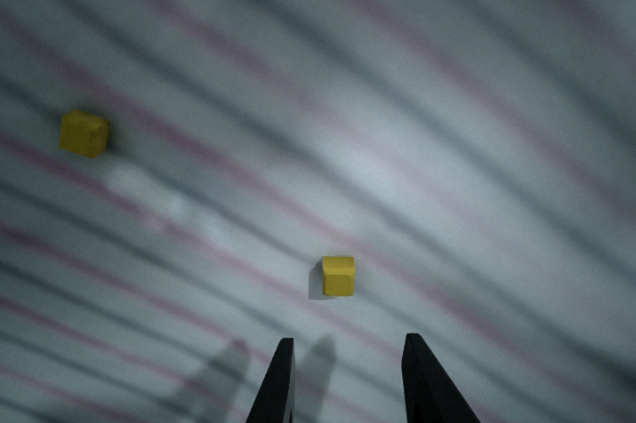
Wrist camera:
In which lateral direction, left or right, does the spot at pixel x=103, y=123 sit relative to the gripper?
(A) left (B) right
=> A
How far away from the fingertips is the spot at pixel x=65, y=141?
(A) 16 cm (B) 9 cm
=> B
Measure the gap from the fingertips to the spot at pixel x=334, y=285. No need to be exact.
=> 2 cm
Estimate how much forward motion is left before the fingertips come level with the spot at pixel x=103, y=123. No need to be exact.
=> 4 cm
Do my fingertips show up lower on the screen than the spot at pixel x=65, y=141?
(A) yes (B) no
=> A
